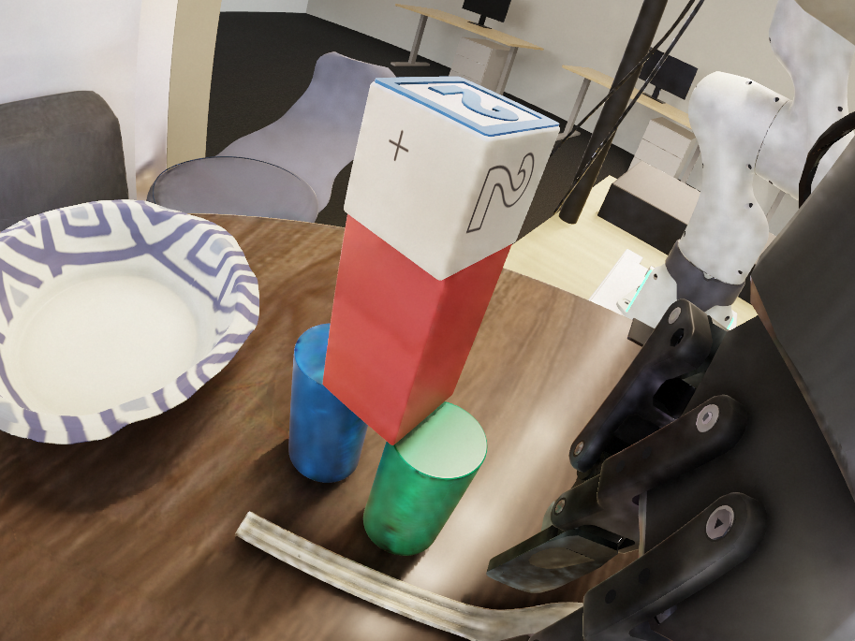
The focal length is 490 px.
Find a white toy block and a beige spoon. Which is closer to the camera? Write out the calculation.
White toy block: pixel (473, 181), depth ≈ 8.4 cm
Beige spoon: pixel (438, 615), depth ≈ 13.4 cm
Depths: 8.4 < 13.4
Closer to the camera: white toy block
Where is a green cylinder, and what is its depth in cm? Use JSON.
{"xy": [445, 447], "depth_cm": 13.3}
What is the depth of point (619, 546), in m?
0.118
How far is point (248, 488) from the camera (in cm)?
15.7
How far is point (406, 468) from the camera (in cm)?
12.6
